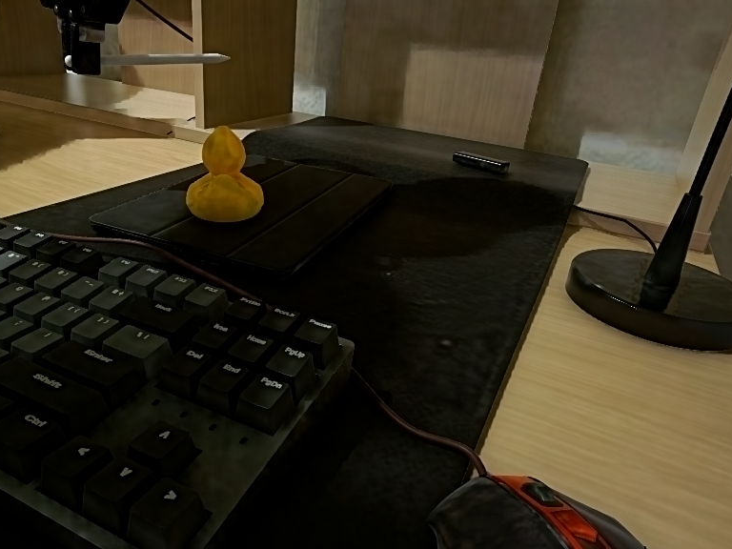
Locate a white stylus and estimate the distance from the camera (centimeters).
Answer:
[120, 61], 45.5 centimeters

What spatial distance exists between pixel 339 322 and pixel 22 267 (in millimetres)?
178

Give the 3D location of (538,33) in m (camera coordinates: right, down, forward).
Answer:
(0.225, -0.317, 0.720)

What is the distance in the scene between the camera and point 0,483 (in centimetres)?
17.3

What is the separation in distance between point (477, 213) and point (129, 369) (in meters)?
0.40

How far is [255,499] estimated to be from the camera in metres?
0.19

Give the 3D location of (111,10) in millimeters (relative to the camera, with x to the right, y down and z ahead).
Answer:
(-195, -202, 395)

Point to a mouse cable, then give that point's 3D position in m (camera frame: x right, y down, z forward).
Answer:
(420,435), at (0.024, 0.072, 0.240)

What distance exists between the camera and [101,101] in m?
0.85

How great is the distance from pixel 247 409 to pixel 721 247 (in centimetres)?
79.6

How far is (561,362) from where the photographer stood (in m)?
0.32

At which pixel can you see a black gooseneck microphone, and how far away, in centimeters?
(722, 315), 35.3 centimeters

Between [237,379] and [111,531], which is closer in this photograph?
[111,531]

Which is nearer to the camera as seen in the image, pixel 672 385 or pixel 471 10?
pixel 672 385

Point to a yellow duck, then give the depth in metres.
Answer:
[225, 163], 0.411 metres

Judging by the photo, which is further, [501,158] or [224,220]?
[501,158]

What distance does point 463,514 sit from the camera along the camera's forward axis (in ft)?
0.61

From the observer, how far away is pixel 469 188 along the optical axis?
577 mm

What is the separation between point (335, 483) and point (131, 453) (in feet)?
0.26

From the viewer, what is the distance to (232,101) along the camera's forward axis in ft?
2.50

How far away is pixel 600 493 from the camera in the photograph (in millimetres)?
232
